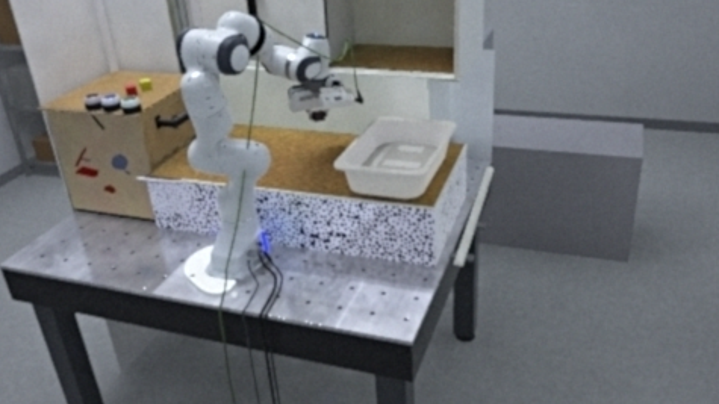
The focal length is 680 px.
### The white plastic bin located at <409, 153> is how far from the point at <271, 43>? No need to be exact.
0.6 m

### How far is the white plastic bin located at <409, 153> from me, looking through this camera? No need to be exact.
2.2 m

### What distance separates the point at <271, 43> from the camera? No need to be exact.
1.9 m

